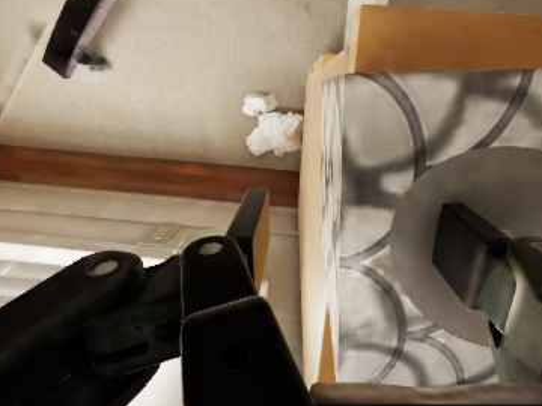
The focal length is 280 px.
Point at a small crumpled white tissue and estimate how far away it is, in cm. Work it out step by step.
Location: (252, 99)
Opposite edges: (245, 104), (278, 104)
Apparent size = 278 − 245 = 33 px
Actual size ≈ 10.8 cm
Distance = focal length × actual size / apparent size = 280 × 10.8 / 33 = 91.6 cm
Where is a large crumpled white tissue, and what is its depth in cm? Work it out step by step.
Location: (289, 136)
Opposite edges: (251, 133), (301, 133)
Apparent size = 301 − 251 = 50 px
Actual size ≈ 16.7 cm
Distance = focal length × actual size / apparent size = 280 × 16.7 / 50 = 93.5 cm
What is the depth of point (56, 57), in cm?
78.6
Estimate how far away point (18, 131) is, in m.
0.997
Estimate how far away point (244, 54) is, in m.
0.890
